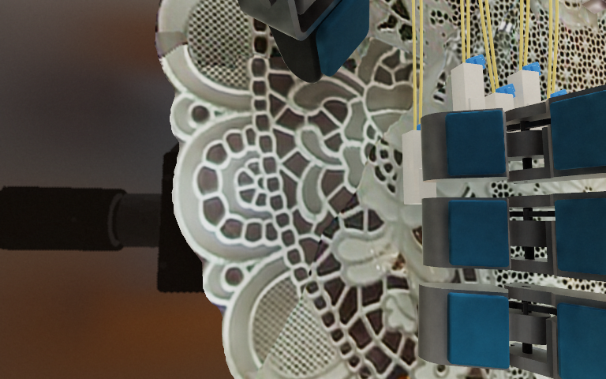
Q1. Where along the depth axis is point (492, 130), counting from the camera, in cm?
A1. 12.3 centimeters

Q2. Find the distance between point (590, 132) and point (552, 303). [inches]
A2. 2.1 inches

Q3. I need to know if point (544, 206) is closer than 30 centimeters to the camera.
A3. yes

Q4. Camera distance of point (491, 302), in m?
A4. 0.115 meters

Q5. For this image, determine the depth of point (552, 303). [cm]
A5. 11.3 centimeters

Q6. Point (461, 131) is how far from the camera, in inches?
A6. 4.9 inches

